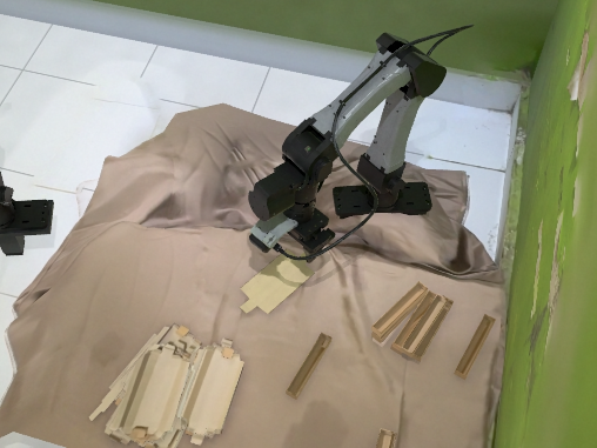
Planning a pinch grasp: is the cardboard blank near (222, 378) narrower than the 0.1 meters finger gap? Return a boolean. Answer: True
Tell me how far it is between the folded tray near (403, 302) and the cardboard blank near (222, 378). Round it. Answer: Approximately 0.4 meters
Let me know the depth of the cardboard blank near (222, 378). Round it. Answer: Approximately 1.5 meters
